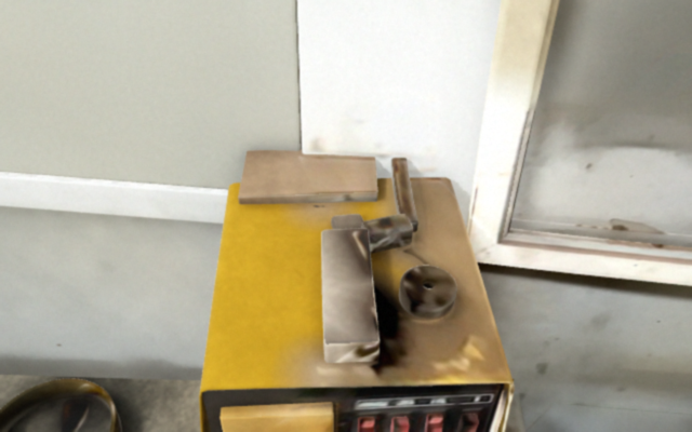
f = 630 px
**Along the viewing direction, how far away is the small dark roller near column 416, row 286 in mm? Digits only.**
431

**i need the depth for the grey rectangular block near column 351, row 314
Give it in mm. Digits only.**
406

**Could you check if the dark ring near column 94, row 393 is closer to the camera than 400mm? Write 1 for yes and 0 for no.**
0

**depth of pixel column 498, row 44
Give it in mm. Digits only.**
431

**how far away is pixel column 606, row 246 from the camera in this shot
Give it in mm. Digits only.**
532

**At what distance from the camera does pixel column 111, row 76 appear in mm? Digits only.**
532

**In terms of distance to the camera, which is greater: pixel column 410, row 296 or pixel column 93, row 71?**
pixel column 93, row 71

